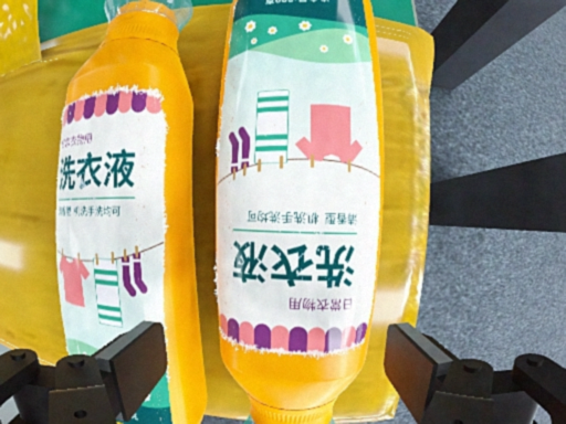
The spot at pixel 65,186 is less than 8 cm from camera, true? Nope.
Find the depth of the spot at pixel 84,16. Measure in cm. It's roughly 19.6 cm from the lens.
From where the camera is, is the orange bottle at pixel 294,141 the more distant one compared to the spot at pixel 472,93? Nope.
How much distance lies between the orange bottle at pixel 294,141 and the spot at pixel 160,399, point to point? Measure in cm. Close to 14.4 cm.
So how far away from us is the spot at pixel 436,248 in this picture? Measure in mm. Looks like 893 mm.
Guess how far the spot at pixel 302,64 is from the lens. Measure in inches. The depth is 4.8 in.
